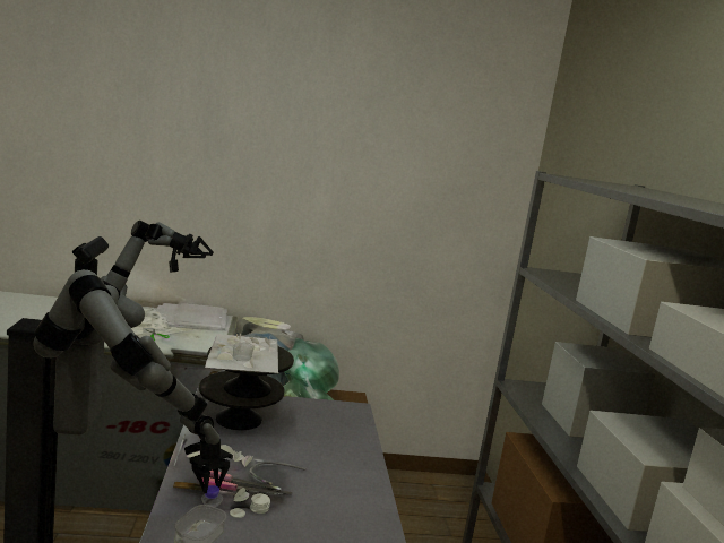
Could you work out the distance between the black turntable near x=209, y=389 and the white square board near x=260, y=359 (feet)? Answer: 0.7ft.
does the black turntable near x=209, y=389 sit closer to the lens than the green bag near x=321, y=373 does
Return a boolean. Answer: True
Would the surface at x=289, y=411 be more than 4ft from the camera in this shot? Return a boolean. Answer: True
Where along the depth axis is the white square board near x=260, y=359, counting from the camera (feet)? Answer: 7.3ft.
